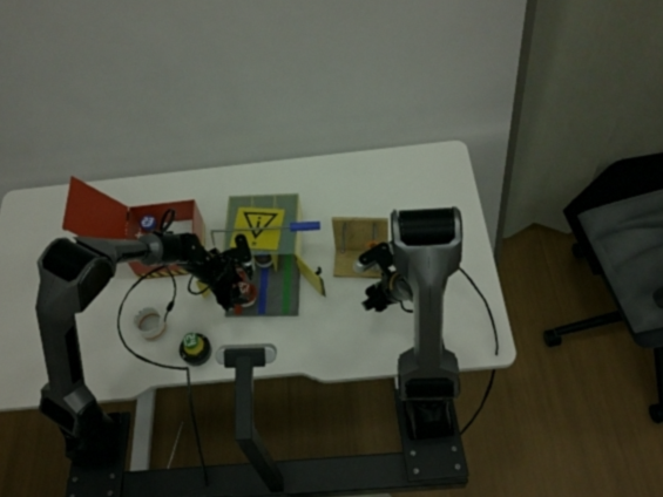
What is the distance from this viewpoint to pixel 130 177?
65.98 inches

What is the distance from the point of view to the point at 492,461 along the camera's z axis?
196.2 centimetres

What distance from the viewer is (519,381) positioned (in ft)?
6.829

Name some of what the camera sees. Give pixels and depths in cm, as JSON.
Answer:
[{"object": "white hollow cylinder", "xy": [149, 327], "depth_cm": 143.8}, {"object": "sign", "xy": [245, 220], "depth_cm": 145.9}]

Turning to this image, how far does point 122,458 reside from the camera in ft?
3.910

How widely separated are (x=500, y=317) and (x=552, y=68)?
2.195 feet

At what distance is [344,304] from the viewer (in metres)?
1.441

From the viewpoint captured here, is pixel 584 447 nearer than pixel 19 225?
No

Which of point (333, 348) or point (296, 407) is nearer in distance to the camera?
point (333, 348)

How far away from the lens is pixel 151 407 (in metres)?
2.073

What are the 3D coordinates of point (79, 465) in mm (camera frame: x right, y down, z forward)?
(-459, 396, 1177)

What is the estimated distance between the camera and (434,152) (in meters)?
1.644

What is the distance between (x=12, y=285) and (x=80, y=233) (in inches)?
12.87

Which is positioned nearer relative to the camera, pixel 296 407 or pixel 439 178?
pixel 439 178

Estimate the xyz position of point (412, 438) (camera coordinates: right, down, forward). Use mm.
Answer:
(139, 330, 1154)

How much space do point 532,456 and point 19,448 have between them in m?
1.591

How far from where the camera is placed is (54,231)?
160.2 cm

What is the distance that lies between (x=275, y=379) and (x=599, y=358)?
1020 mm
